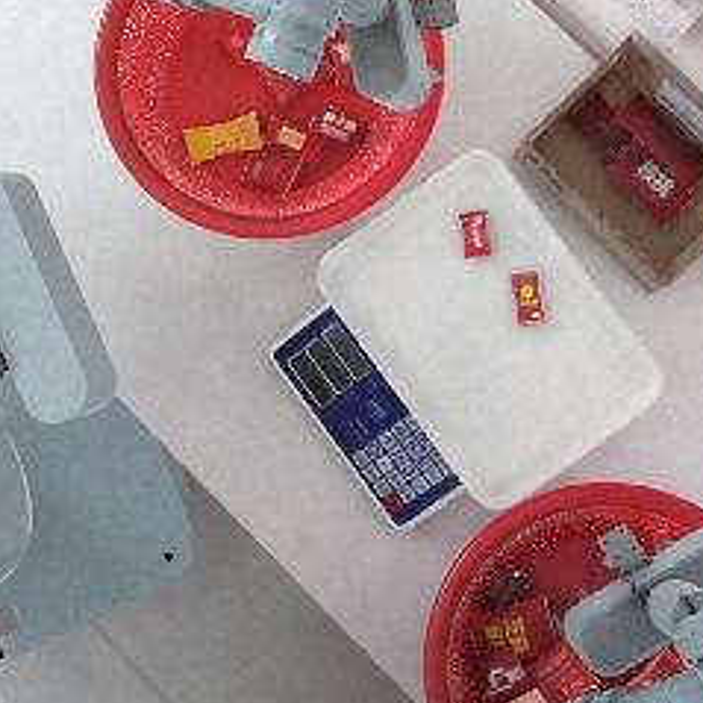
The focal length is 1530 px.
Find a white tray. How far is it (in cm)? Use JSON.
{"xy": [527, 413], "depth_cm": 148.2}
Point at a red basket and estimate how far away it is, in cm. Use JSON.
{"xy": [130, 122], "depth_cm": 154.9}
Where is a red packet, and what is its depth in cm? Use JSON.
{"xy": [648, 183], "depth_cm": 157.9}
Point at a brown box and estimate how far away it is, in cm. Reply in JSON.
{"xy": [677, 245], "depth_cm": 158.8}
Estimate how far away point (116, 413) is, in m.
1.995
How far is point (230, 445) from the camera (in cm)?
160.1
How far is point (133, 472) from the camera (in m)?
1.984
